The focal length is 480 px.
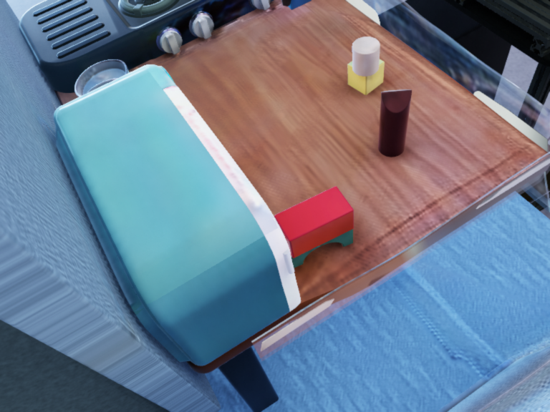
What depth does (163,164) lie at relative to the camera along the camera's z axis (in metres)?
0.329

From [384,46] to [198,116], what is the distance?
13.37 inches

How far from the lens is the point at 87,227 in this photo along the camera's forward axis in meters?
0.321

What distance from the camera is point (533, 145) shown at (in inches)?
19.00

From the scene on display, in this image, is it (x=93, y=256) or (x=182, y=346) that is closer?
(x=93, y=256)

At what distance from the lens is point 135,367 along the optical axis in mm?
301

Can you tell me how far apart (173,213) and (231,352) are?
0.537ft

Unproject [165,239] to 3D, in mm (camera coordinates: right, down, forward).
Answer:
(-68, 21, 299)

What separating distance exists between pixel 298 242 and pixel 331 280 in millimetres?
58

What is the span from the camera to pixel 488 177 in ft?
1.538

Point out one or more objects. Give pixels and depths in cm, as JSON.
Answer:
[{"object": "long red block", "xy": [312, 222], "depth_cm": 39.6}, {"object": "stove knob", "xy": [202, 28], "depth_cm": 63.6}, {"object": "dark brown pointed block", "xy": [390, 134], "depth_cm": 47.0}, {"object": "white cylinder", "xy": [367, 49], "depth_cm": 50.6}]

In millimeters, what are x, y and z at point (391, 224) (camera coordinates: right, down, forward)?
(109, 18, 453)

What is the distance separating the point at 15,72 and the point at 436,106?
1.357ft

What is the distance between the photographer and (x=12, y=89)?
0.340 m

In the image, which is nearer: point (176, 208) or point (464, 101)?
point (176, 208)

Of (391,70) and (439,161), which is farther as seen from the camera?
(391,70)

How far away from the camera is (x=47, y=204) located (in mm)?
248

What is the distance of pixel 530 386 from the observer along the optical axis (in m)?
0.420
